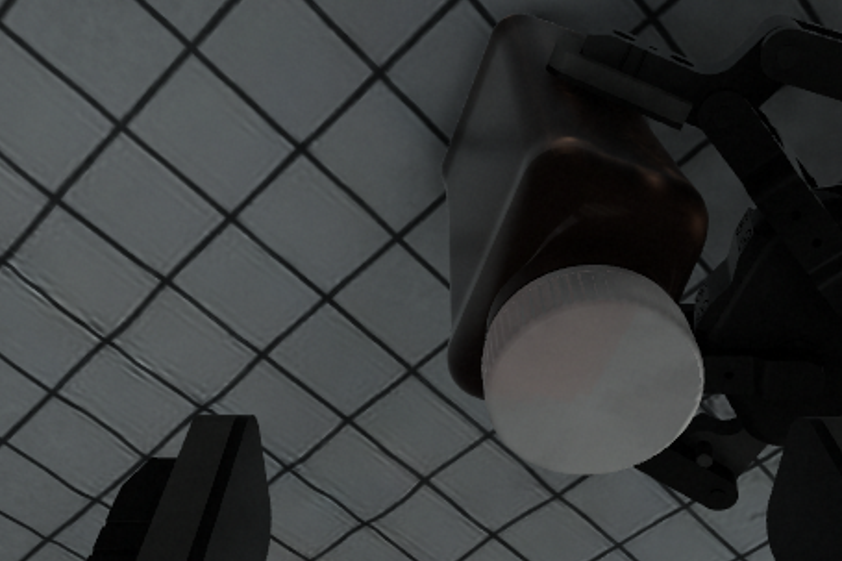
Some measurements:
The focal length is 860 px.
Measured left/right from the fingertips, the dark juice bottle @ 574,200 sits 15 mm to the right.
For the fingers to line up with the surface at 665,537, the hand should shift 96 mm to the right.
